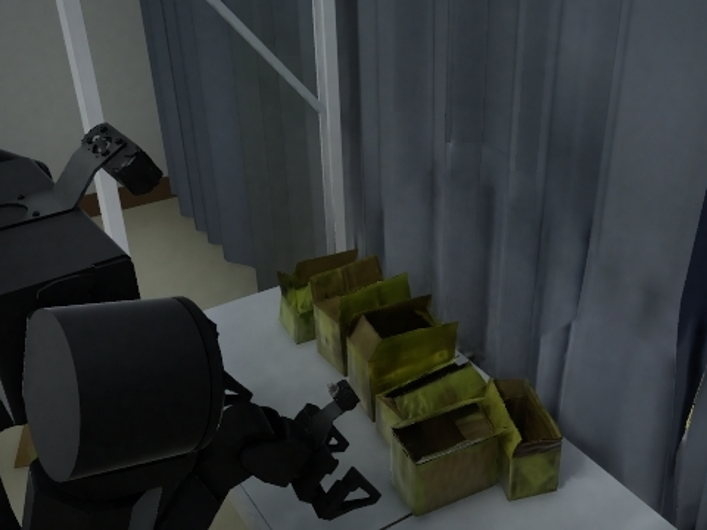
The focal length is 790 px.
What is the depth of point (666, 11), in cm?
93.0
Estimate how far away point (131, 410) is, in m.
0.525
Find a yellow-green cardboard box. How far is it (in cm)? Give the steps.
Location: (429, 463)
Edge pixels: (391, 474), (497, 439)
Apparent span = sqrt((497 - 391)^2 + (474 - 439)^2) = 112 px
Actual span: about 17.2 cm
Distance from the camera = focal length * actual span / apparent span = 790 * 17.2 / 112 = 121.3 cm
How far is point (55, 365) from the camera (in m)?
0.532
